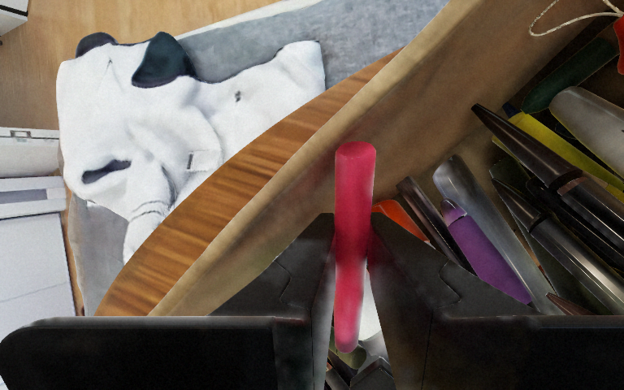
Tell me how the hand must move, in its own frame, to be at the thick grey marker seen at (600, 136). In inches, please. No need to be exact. Right by 3 inches, up by 1 inch, forward by 1 inch.
